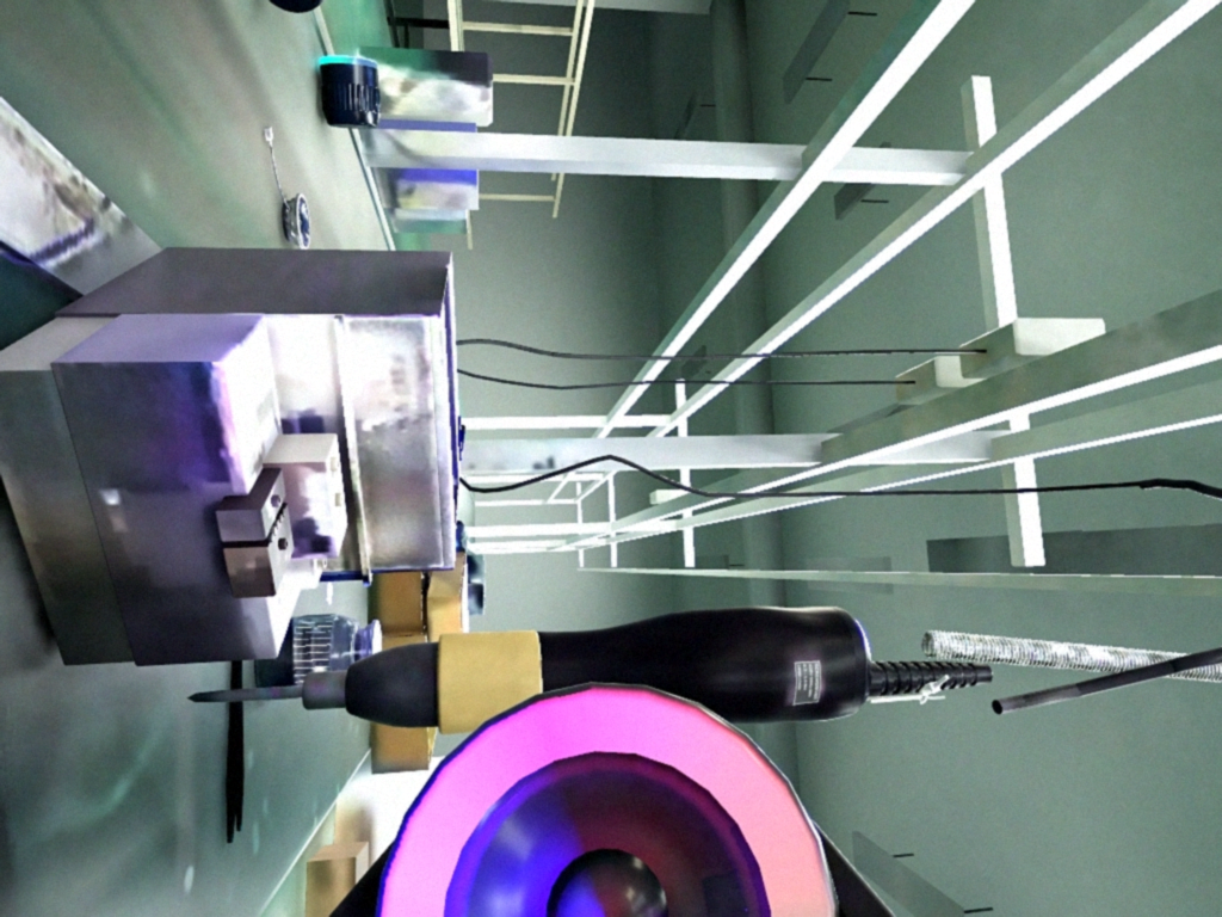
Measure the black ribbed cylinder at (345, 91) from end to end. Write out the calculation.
Real size ~ 5.8 cm
Opposite edges: (321, 91), (379, 91)
Size in pixels = 379 - 321 = 58 px
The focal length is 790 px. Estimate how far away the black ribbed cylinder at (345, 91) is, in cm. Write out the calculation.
Depth = focal length * real size / size in pixels = 790 * 5.8 / 58 = 79.0 cm
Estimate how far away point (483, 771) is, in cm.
10.1
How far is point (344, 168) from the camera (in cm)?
95.0
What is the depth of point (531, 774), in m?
0.101
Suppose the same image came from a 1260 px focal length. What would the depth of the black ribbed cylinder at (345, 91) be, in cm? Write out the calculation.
Depth = focal length * real size / size in pixels = 1260 * 5.8 / 58 = 126.0 cm
